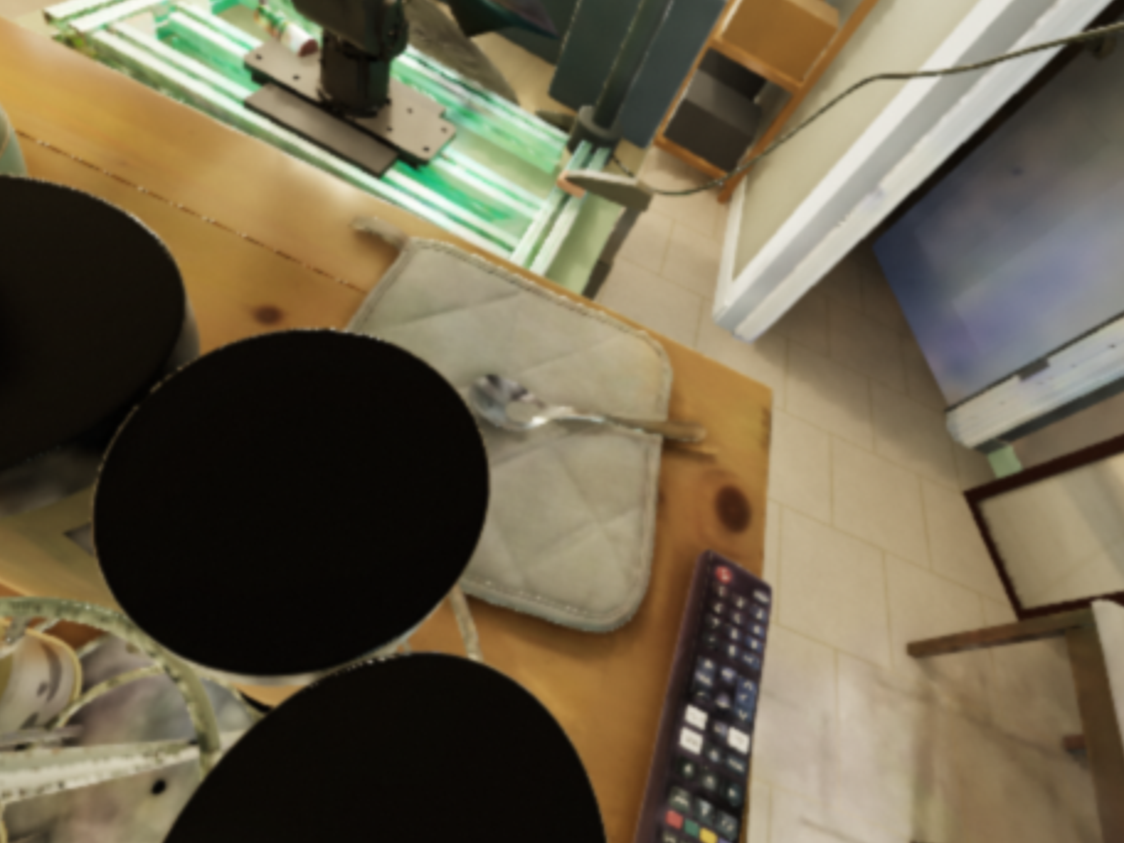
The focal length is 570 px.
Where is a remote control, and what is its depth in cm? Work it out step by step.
Position in the image: (703, 733)
Edge pixels: (651, 758), (749, 776)
Size in the image = sqrt((749 - 651)**2 + (776 - 758)**2) = 100 px
True size ~ 4.6 cm
Depth = focal length * true size / size in the image = 570 * 4.6 / 100 = 26.2 cm
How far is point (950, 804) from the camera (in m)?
1.24
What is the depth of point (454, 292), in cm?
38.1
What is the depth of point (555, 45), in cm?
81.9
